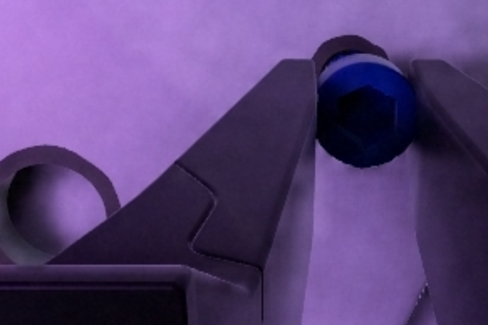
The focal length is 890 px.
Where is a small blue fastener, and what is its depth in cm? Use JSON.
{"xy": [383, 111], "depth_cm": 10.8}
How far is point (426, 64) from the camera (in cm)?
10.6
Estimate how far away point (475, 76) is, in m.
0.129
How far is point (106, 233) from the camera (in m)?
0.065
